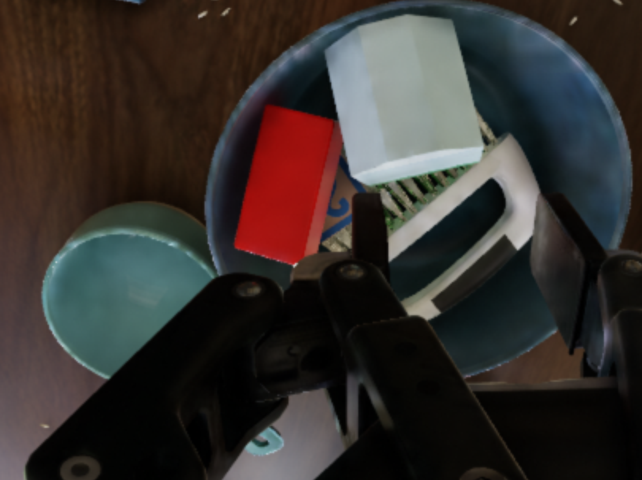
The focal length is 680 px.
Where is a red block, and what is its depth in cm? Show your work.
Location: (294, 182)
Edges: (272, 257), (306, 112)
Apparent span = √((306 - 272)² + (257 - 112)²) = 149 px
Real span ≈ 5.8 cm
Distance from the camera = focal length × real span / apparent span = 680 × 5.8 / 149 = 26.5 cm
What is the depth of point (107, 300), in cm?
34.4
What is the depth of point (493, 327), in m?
0.32
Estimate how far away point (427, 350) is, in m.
0.09
